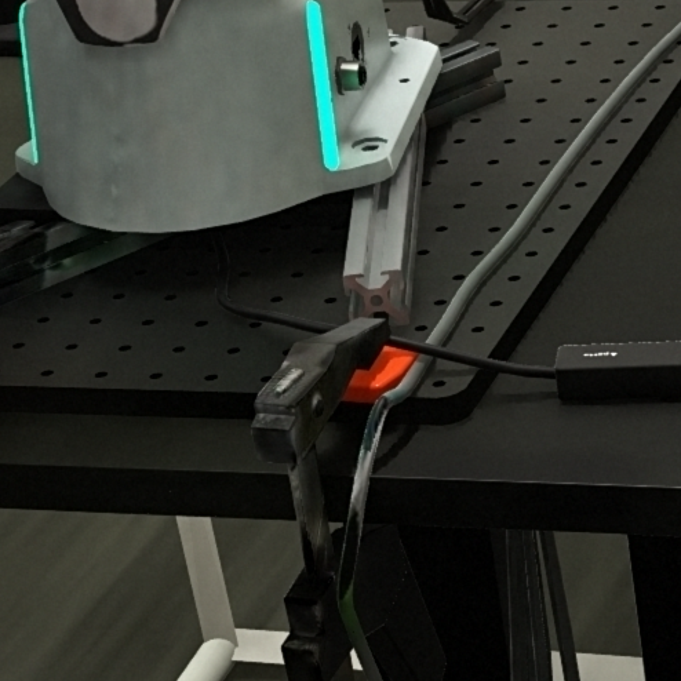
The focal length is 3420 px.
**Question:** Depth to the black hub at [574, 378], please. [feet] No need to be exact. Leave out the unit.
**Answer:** 5

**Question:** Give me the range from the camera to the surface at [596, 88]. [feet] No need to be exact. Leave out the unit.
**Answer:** 5

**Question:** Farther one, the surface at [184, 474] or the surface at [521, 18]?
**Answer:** surface at [521, 18]

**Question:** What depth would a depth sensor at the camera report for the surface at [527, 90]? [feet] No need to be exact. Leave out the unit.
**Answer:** 6

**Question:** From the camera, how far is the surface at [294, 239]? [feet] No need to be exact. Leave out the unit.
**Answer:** 5

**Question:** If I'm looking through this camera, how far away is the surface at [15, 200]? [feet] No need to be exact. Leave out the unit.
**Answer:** 5

